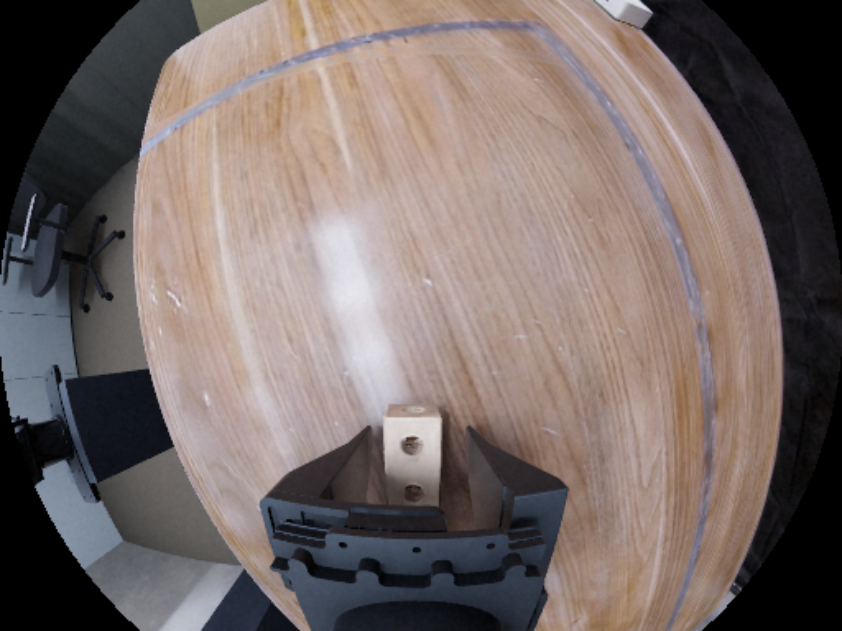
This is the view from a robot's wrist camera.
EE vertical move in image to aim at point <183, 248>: Up.
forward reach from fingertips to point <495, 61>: 0.016 m.
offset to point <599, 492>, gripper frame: Right: 0.143 m, down: 0.071 m, forward: 0.018 m.
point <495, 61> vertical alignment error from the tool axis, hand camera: Up: 0.299 m.
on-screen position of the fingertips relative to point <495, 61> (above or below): Below.
